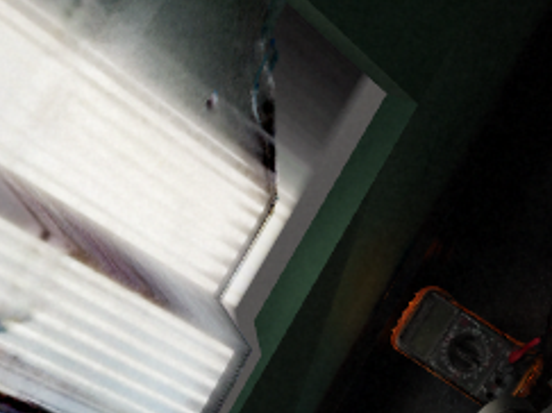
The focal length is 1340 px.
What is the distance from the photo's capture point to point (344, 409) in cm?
168.6

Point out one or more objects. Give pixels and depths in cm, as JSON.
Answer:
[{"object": "orange multimeter", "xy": [437, 332], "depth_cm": 161.8}]

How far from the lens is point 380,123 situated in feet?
5.47

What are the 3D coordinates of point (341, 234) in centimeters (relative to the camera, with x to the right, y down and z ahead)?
(8.0, 3.4, 162.4)

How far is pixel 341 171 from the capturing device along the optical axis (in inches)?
65.78

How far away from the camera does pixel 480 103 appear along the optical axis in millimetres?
1716

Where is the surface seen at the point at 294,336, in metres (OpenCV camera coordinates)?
(0.022, 0.158, 1.621)

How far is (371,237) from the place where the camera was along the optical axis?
1658mm

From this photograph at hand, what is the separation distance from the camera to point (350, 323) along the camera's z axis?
1.68 metres

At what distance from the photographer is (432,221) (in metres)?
1.72

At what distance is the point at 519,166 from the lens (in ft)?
5.81
